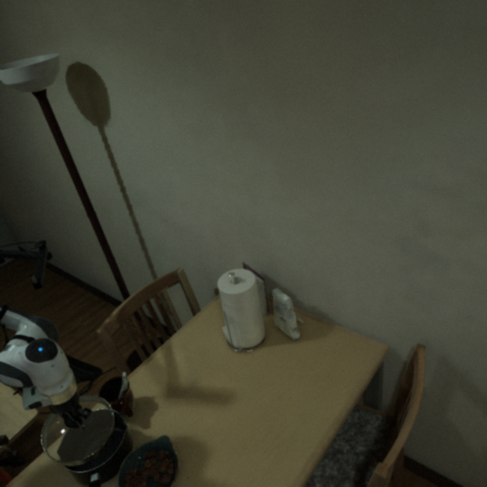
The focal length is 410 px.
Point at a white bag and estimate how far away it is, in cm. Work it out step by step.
Position in the image: (282, 316)
Opposite edges: (272, 293), (298, 339)
Size in pixels = √((298 - 272)² + (339 - 293)²) = 53 px
True size ≈ 20.8 cm
Depth = focal length · true size / size in pixels = 410 · 20.8 / 53 = 160.9 cm
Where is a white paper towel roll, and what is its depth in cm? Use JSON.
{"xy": [235, 297], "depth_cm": 143.0}
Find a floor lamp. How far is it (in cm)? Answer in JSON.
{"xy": [36, 72], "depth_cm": 155.3}
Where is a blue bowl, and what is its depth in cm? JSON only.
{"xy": [132, 458], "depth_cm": 126.7}
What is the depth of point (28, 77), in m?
1.55
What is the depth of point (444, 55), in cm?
91.1
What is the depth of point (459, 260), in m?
1.15
